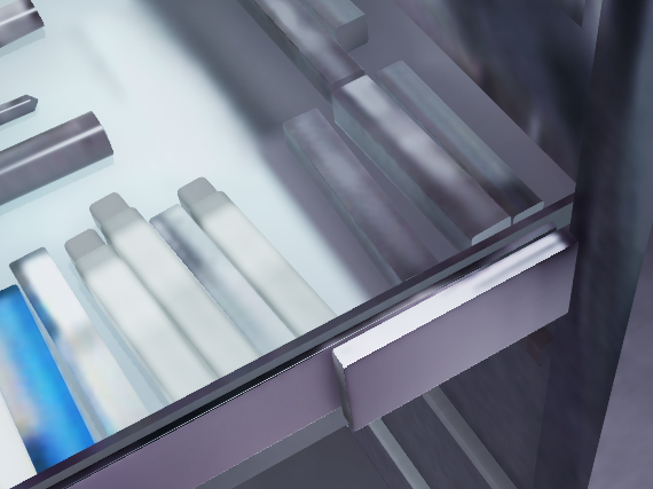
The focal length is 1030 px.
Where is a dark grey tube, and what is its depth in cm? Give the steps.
Location: (17, 162)
Edges: (9, 146), (30, 192)
Size in pixels = sqrt((30 - 9)**2 + (192 - 146)**2) = 51 px
Actual size ~ 1.9 cm
Depth = focal length * actual size / size in pixels = 1030 * 1.9 / 51 = 38.4 cm
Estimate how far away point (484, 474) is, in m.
0.531
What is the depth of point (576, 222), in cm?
32.0
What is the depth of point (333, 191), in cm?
38.9
